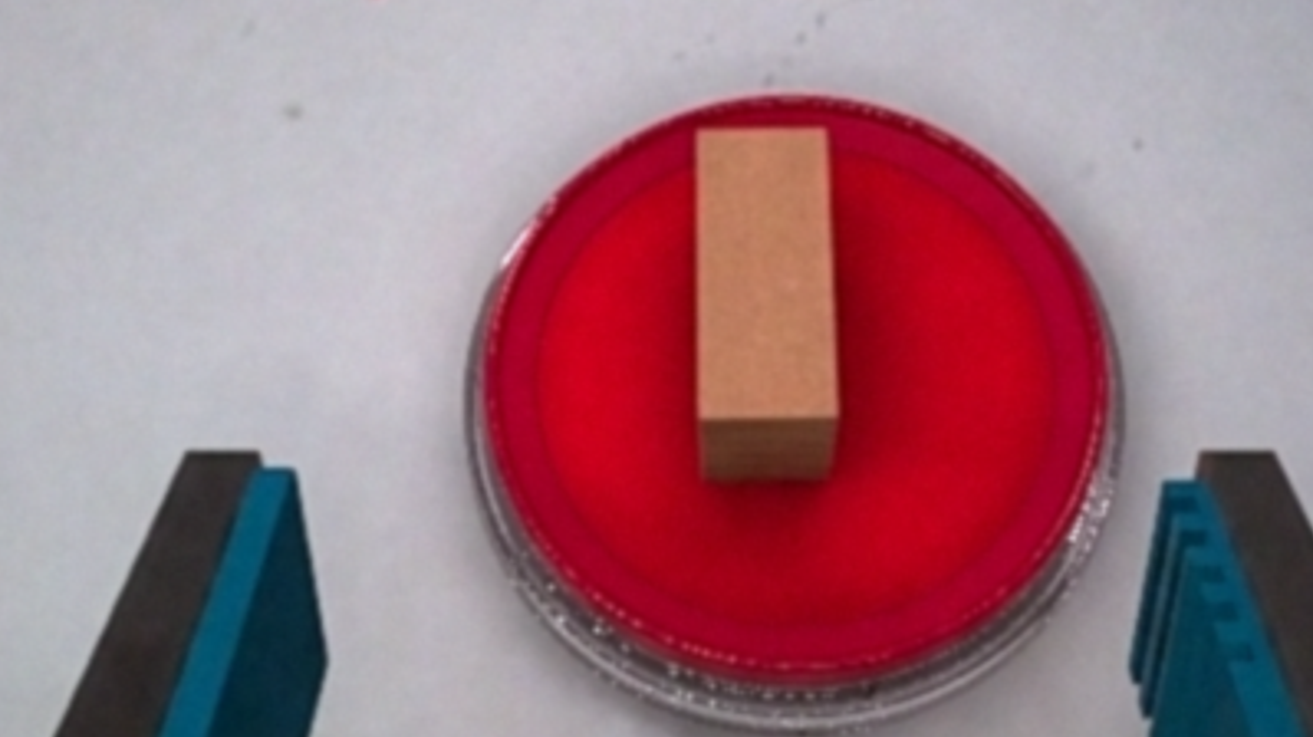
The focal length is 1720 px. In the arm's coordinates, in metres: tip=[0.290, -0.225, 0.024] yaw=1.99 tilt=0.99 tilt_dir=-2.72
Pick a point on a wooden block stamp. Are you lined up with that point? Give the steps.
Wooden block stamp: pixel (768, 199)
Where the gripper would land if lowered vertically: (731, 725)
Gap right in the image: about 0.005 m
Gap up in the image: about 0.051 m
Image right, in the arm's axes = (cos(yaw), sin(yaw)) = (cos(1.99), sin(1.99)) = (-0.407, 0.913)
Image up, in the arm's axes = (-sin(yaw), cos(yaw)) = (-0.913, -0.407)
Move = gap right * image right + gap up * image up = 0.005 * (-0.407, 0.913) + 0.051 * (-0.913, -0.407) = (-0.049, -0.016) m
New position = tip + move = (0.290, -0.225) + (-0.049, -0.016) = (0.241, -0.241) m
Length of the move = sqrt((-0.049)^2 + (-0.016)^2) = 0.052 m
Lined up (within 0.02 m)? 0.052 >= 0.02, so no
